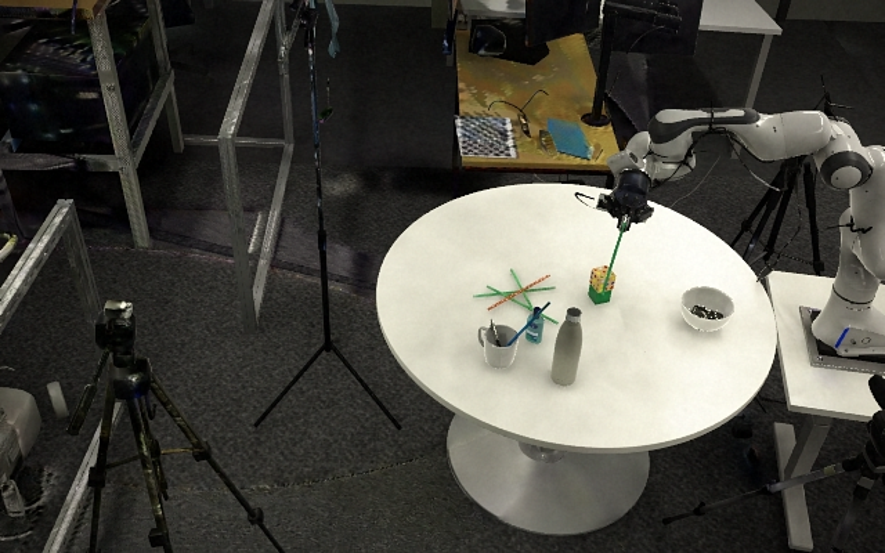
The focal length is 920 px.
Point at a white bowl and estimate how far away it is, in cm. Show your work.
Location: (714, 302)
Opposite edges: (680, 308), (734, 308)
Size in the image = 734 - 680 = 54 px
True size ≈ 16.2 cm
Distance from the camera = focal length * true size / size in the image = 920 * 16.2 / 54 = 276.0 cm
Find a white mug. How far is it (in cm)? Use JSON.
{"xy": [502, 355], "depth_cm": 246.8}
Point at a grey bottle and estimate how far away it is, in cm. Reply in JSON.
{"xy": [567, 367], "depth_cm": 242.4}
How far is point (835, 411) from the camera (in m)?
2.45
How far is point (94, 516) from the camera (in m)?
2.27
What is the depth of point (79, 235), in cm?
284.1
